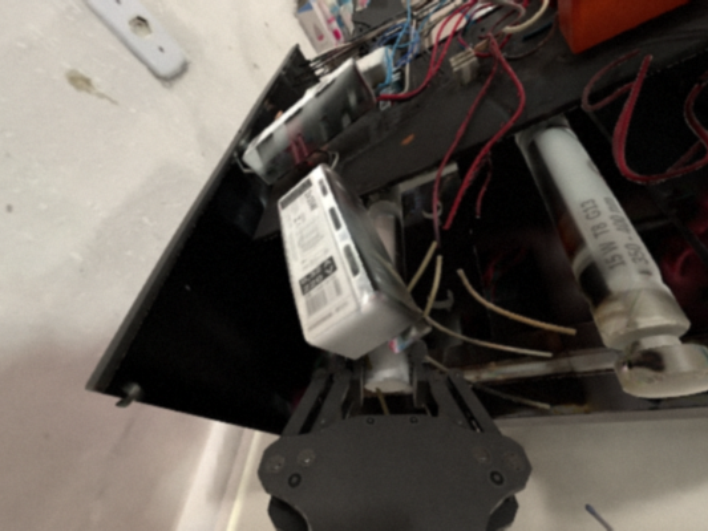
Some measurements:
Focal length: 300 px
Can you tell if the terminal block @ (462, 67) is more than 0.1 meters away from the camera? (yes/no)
Yes.
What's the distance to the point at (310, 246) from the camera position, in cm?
14.3 centimeters from the camera.
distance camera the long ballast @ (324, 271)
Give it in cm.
It's 12.7 centimeters away.
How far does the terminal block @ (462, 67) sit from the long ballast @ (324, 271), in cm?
I get 17.8 centimeters.
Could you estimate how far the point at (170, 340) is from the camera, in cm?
Close to 18.2 centimeters.
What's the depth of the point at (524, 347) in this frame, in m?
Roughly 0.182 meters.
